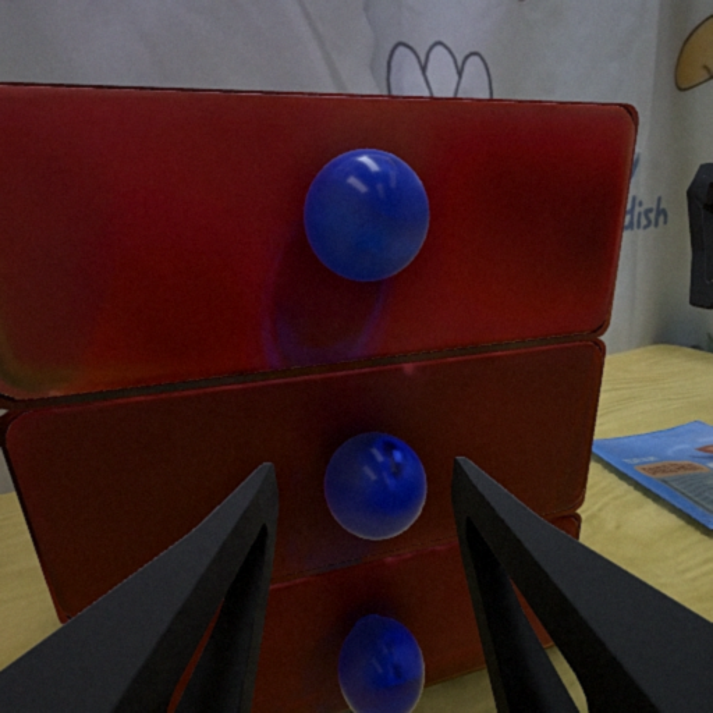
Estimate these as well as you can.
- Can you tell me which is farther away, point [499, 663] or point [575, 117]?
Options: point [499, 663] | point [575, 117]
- point [575, 117]
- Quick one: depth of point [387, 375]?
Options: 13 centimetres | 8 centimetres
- 13 centimetres
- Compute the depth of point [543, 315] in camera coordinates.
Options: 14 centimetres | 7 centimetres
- 14 centimetres
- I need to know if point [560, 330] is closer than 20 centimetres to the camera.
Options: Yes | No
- Yes
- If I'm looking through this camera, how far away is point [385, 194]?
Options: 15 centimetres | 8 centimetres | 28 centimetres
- 8 centimetres
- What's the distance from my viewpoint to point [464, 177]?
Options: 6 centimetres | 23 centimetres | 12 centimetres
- 12 centimetres
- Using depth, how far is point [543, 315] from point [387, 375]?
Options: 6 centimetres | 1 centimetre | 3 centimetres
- 6 centimetres
